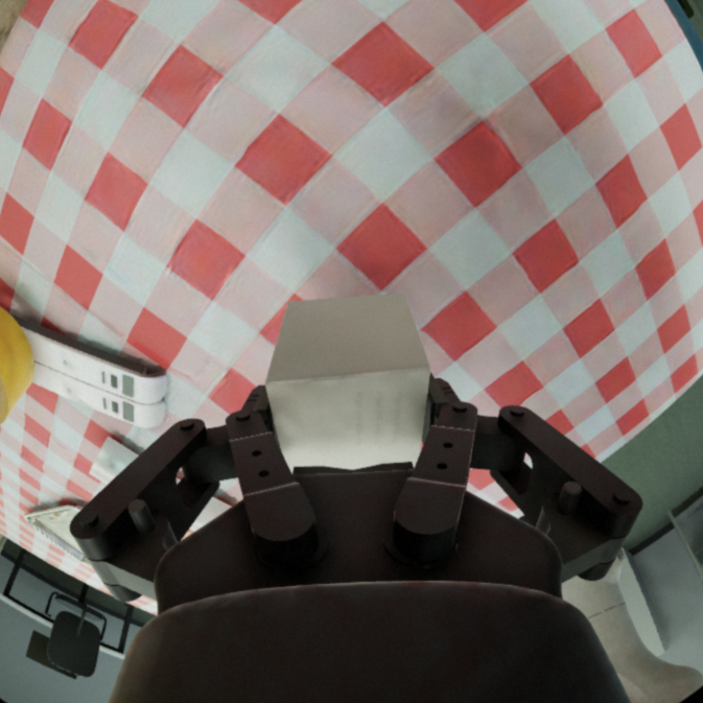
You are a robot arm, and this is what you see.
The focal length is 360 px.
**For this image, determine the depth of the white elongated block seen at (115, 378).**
24.3 centimeters.

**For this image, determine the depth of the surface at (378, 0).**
13.0 centimeters.

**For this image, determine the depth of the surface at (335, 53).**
15.0 centimeters.

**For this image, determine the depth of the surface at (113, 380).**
24.4 centimeters.

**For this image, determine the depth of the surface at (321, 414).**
12.3 centimeters.

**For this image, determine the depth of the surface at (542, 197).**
19.4 centimeters.

